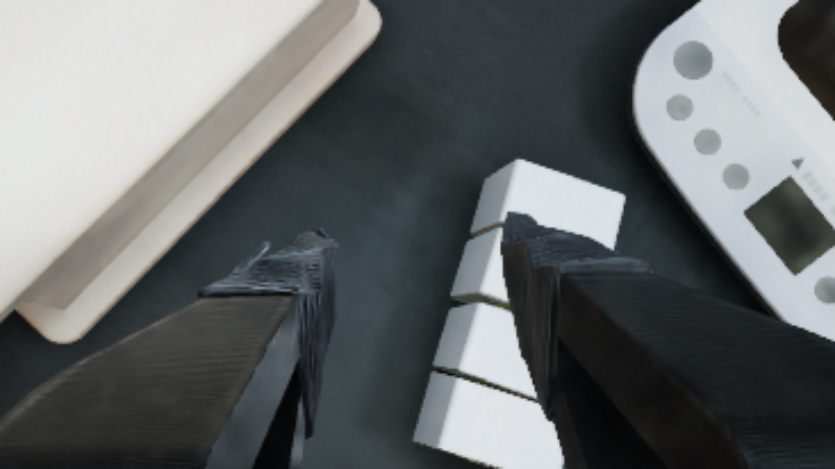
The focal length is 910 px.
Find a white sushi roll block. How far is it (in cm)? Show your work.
Position in the image: (474, 424)
Edges: (483, 464), (505, 394)
Span in the image = √((505 − 483)² + (464 − 394)²) = 73 px
Real span ≈ 2.0 cm
Depth = focal length × real span / span in the image = 910 × 2.0 / 73 = 24.9 cm
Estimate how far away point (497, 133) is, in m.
0.32
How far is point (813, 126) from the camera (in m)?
0.31
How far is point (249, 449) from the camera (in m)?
0.09
